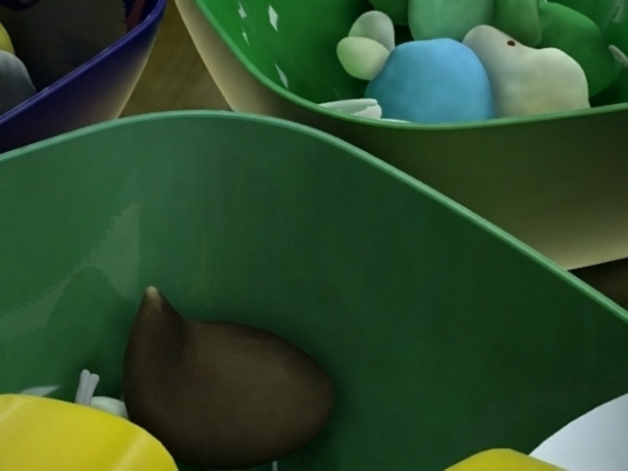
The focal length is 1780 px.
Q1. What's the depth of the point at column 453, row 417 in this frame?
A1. approximately 15.2 inches

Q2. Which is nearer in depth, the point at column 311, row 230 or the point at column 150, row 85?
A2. the point at column 311, row 230

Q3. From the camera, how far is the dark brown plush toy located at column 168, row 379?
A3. approximately 15.2 inches

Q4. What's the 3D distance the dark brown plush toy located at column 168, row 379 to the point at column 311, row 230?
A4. approximately 2.0 inches

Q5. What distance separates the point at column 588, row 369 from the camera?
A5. approximately 14.2 inches

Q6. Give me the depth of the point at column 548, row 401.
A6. approximately 14.5 inches

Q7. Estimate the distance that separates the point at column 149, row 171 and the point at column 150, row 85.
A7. approximately 7.2 inches

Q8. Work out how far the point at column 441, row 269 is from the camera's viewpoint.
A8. approximately 15.3 inches

